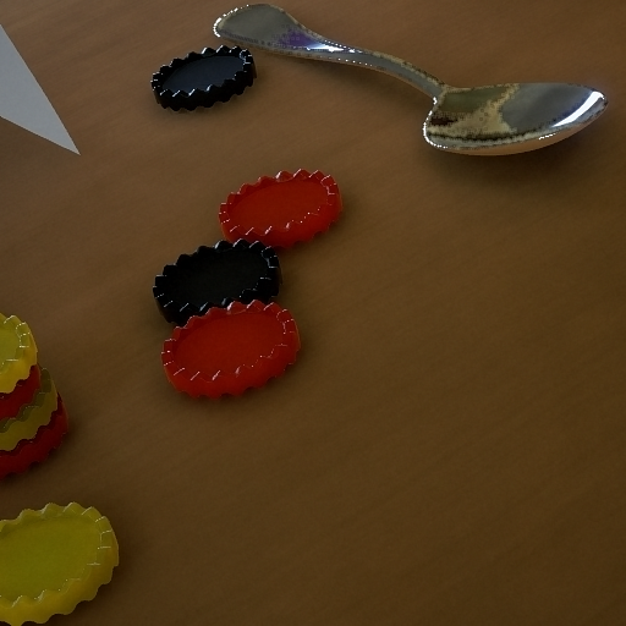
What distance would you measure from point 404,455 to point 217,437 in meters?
0.046

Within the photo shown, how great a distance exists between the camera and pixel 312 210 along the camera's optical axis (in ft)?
1.616

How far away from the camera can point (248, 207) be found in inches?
19.79

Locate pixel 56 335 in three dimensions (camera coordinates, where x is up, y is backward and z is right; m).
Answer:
(-0.006, -0.477, -0.064)

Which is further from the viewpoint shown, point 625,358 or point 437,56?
point 437,56

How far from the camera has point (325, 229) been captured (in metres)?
0.490

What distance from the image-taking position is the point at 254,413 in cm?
42.6

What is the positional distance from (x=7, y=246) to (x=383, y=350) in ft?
0.450

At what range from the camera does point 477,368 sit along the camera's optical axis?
0.421m

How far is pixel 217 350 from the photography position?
1.459 feet

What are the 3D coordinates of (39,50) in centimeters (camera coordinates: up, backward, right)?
(8.9, -64.6, -9.2)

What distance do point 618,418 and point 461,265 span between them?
79 mm

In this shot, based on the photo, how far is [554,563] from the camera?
0.359 meters

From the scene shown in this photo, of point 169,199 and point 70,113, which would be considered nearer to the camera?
point 169,199

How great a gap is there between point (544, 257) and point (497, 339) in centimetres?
3.5

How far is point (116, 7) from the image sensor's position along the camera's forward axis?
0.664 meters

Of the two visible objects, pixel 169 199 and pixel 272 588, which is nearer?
pixel 272 588
